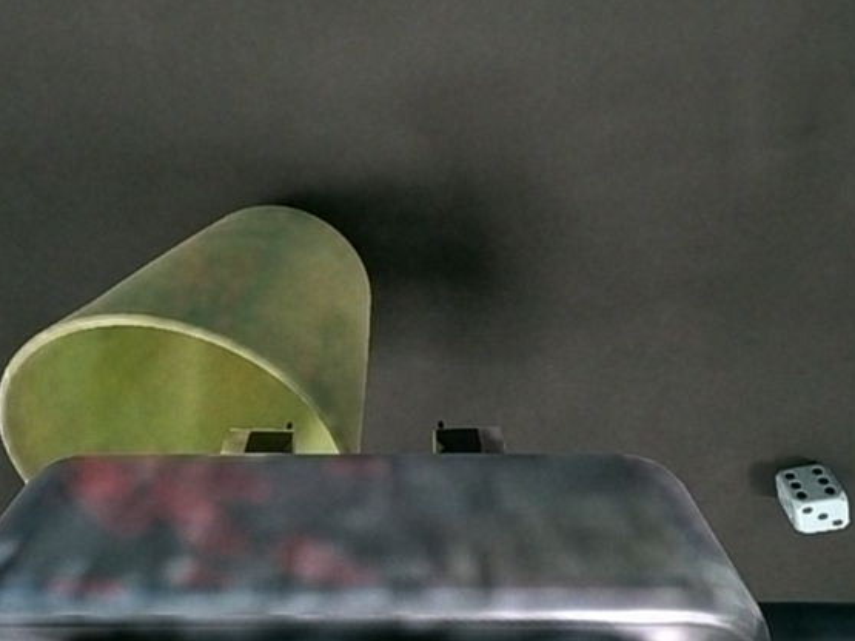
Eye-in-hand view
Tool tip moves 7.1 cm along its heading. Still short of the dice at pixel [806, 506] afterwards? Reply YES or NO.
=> NO
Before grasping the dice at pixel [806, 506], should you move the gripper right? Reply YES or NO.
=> YES
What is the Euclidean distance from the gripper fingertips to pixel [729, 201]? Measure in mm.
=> Around 120 mm
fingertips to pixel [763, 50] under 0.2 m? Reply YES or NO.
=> YES
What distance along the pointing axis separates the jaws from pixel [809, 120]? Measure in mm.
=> Around 53 mm
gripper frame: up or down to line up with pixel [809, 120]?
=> Up
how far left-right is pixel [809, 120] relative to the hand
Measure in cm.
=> Right: 11.3 cm
